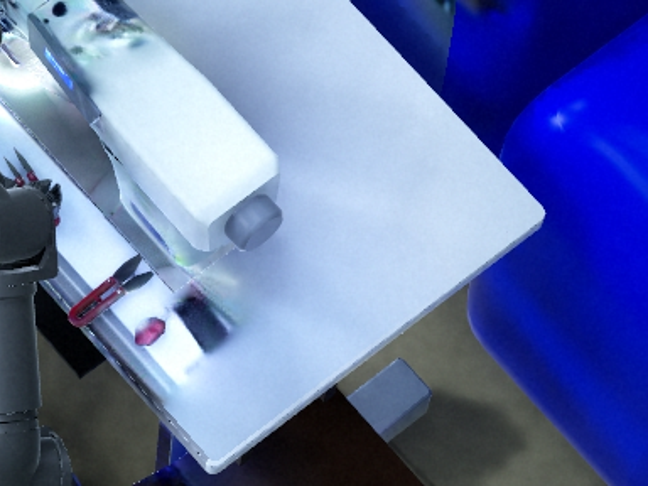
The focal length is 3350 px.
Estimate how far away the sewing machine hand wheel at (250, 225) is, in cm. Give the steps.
Physical size ≈ 7.7 cm
Edge pixels: (232, 243), (275, 201)
Apparent size = √((275 - 232)² + (243 - 201)²) = 60 px
Depth = focal length × physical size / apparent size = 3350 × 7.7 / 60 = 429.9 cm
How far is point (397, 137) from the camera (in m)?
4.59
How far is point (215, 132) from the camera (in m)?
4.31
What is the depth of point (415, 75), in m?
4.63
